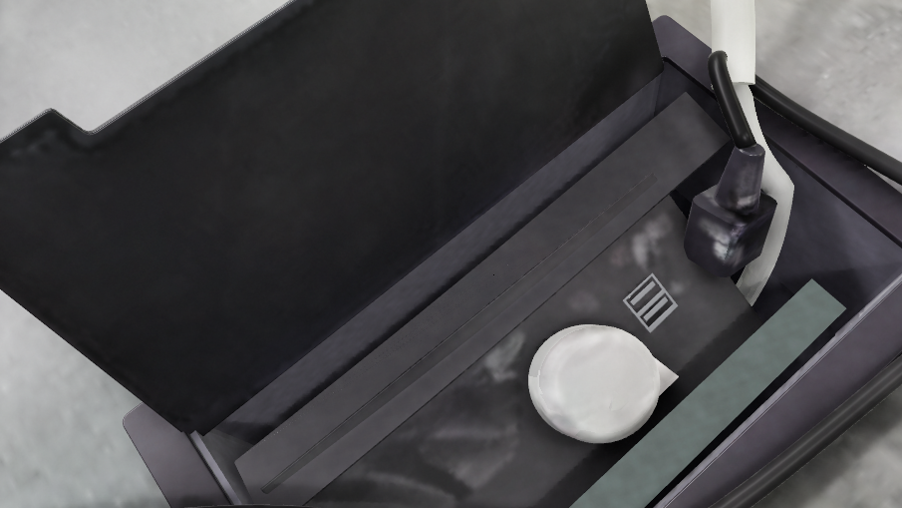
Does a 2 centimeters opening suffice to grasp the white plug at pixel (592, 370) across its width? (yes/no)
No

